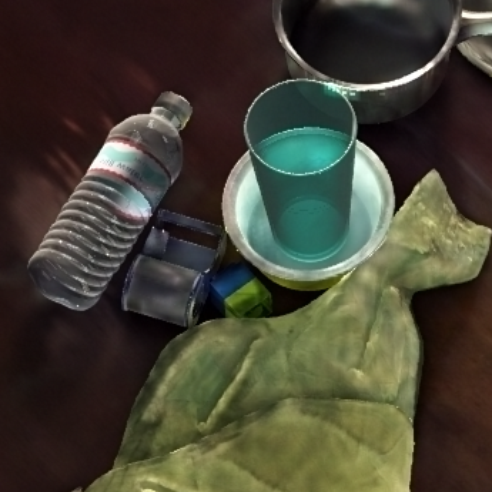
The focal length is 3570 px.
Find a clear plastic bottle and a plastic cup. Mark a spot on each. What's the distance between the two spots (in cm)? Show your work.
Clear plastic bottle: at (91, 217), depth ≈ 281.7 cm
Plastic cup: at (310, 170), depth ≈ 286.3 cm
Gap in the image plane ≈ 17.4 cm
Depth gap = 286.3 − 281.7 = 4.6 cm
Straight-line distance = √(gap in the image plane² + depth gap²) = √(17.4² + 4.6²) = 18.0 cm
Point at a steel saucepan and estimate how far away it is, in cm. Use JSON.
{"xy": [354, 19], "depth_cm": 297.9}
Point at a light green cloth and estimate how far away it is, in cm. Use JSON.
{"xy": [244, 439], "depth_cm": 273.7}
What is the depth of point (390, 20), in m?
2.980
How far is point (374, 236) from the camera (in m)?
2.823
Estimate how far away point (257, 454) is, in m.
2.735
